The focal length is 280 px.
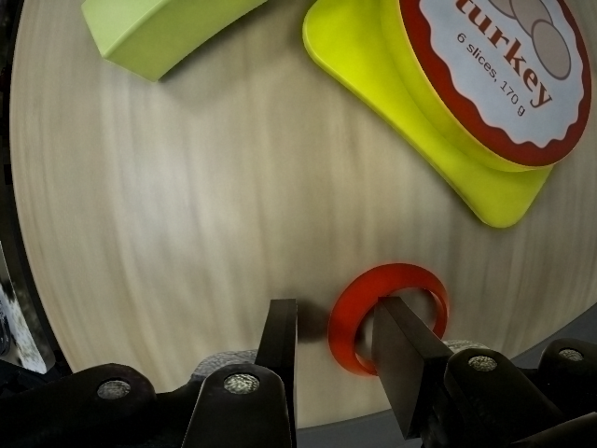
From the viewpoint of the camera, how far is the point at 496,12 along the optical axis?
0.050m

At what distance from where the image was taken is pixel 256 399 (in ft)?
0.102

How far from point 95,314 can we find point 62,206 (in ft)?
0.140

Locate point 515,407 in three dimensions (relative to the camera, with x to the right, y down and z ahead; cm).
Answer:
(2.7, 2.3, 2.3)

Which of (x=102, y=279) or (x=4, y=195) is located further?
(x=4, y=195)

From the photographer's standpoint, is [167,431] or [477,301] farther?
[477,301]

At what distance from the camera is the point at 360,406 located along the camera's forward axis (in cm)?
9.5

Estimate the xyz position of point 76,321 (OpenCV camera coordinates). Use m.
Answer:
(-0.092, 0.040, 0.088)

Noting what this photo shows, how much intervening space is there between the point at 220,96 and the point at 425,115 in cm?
5.6

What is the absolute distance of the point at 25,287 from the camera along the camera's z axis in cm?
17.3

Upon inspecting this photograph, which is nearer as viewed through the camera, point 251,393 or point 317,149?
point 251,393

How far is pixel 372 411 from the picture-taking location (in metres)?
0.096

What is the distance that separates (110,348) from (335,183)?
0.350 ft

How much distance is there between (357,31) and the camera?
0.062 m

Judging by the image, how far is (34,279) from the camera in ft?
0.276

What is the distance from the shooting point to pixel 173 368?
91 millimetres
